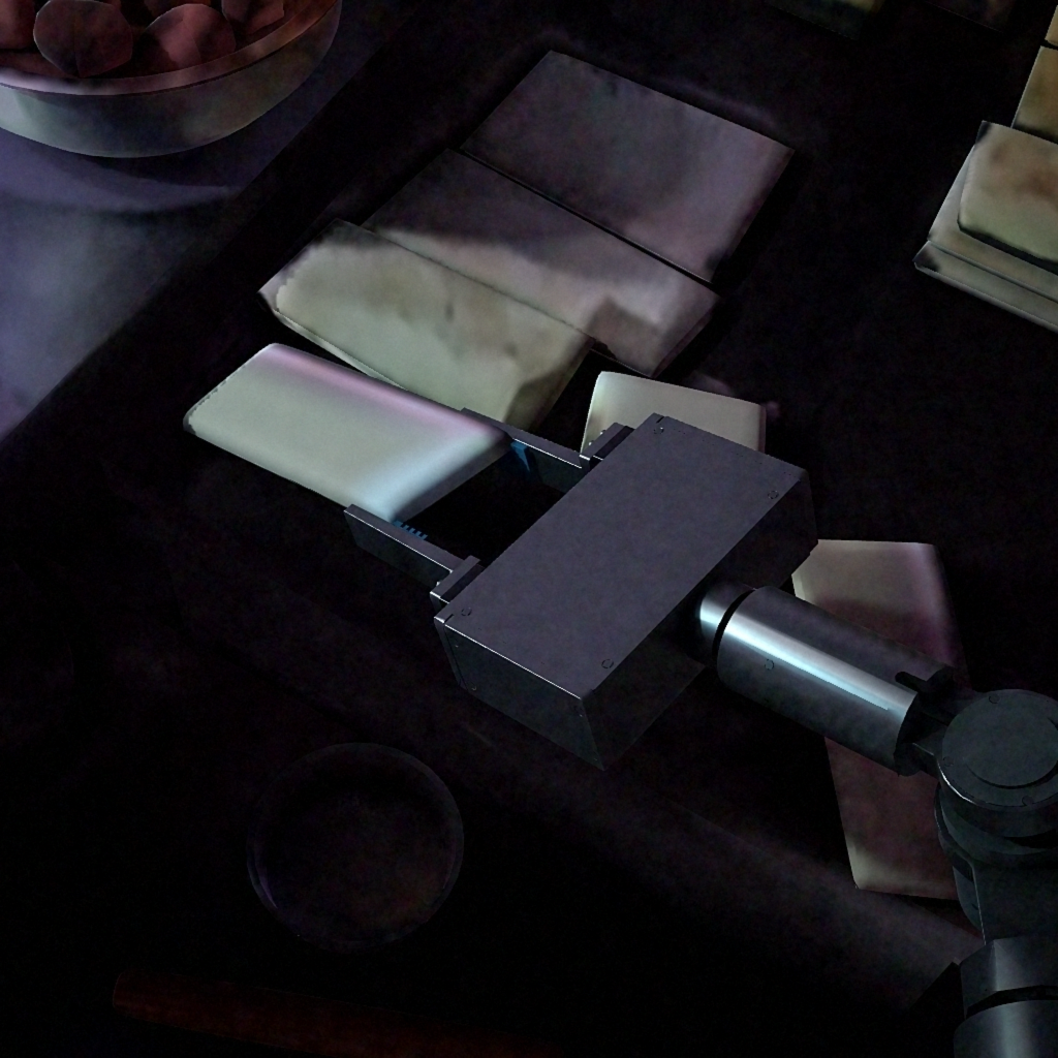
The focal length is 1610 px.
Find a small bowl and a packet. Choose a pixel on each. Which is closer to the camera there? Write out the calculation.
Small bowl: pixel (344, 845), depth ≈ 83.8 cm
Packet: pixel (354, 443), depth ≈ 75.0 cm
Compare the depths: 75.0 < 83.8
Answer: packet
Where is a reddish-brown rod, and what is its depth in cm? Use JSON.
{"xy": [332, 1019], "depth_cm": 78.6}
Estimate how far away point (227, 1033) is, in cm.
78.9
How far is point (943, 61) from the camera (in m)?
1.01
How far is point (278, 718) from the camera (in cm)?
89.9
